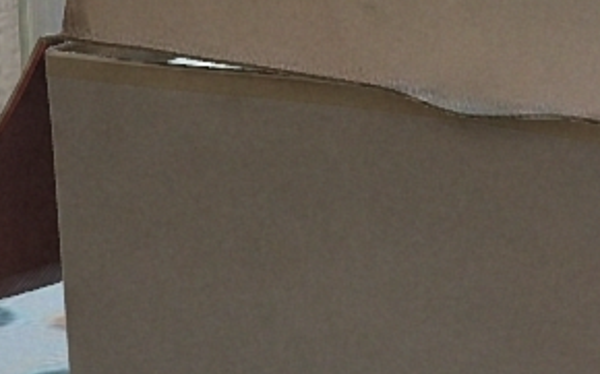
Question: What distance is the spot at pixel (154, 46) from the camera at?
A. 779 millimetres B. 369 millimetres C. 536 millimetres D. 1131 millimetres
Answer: D

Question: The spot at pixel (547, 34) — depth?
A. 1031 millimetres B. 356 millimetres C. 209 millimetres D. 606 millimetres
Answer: A

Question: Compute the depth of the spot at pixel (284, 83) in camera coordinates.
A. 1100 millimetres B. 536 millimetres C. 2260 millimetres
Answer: A

